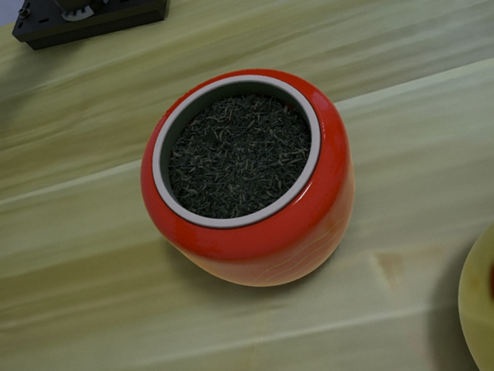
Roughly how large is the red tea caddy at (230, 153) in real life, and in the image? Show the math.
Real size: about 12.8 cm
Endpoints: (172, 104), (337, 244)
Size in pixels = sqrt((337 - 172)^2 + (244 - 104)^2) = 216 px
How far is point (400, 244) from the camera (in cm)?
24.8
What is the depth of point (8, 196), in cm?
36.5
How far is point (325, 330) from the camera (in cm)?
23.8
